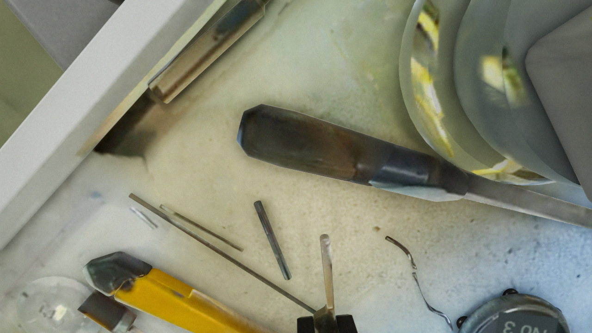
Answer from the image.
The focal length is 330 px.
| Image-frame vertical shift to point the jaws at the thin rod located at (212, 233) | Up. |
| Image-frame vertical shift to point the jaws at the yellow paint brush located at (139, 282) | Up. |
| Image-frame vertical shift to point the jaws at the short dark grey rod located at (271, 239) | Up. |
